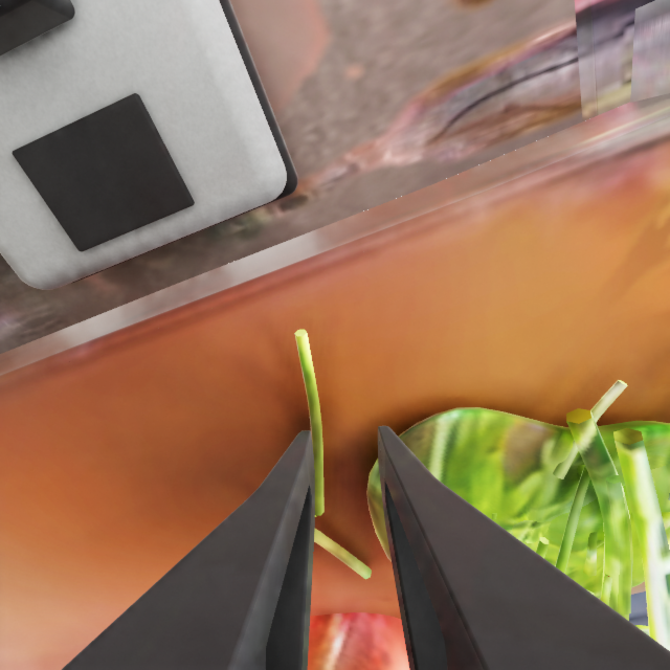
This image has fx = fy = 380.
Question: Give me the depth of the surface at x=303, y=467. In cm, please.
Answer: 8.7 cm

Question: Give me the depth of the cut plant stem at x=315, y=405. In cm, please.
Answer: 11.3 cm

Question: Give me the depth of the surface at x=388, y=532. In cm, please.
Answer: 9.7 cm

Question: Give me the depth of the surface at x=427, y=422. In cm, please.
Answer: 11.4 cm

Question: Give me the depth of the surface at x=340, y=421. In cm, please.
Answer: 12.3 cm

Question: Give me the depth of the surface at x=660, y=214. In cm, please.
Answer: 9.6 cm

